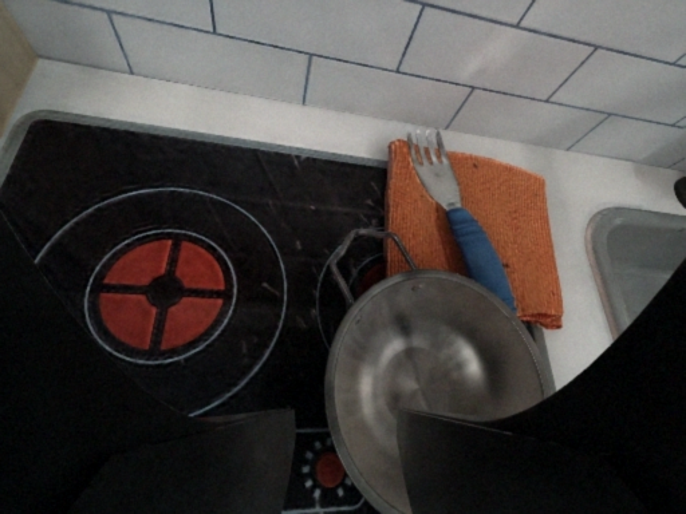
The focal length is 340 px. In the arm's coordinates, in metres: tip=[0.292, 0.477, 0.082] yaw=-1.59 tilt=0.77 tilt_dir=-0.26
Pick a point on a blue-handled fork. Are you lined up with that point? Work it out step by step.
Blue-handled fork: at (444, 186)
Going straight down, the gripper lands at: (337, 418)
Gap right in the image ≈ 0.067 m
Gap up in the image ≈ 0.121 m
Image right, in the arm's axes = (cos(yaw), sin(yaw)) = (cos(-1.59), sin(-1.59)) = (-0.019, -1.000)
Image up, in the arm's axes = (-sin(yaw), cos(yaw)) = (1.000, -0.019)
Move = gap right × image right + gap up × image up = 0.067 × (-0.019, -1.000) + 0.121 × (1.000, -0.019) = (0.120, -0.069) m
Goal = tip + move = (0.292, 0.477) + (0.120, -0.069) = (0.412, 0.408) m
Distance to move = √(0.120² + (-0.069)²) = 0.138 m
Lined up (within 0.02 m)? 0.138 ≥ 0.02, so no
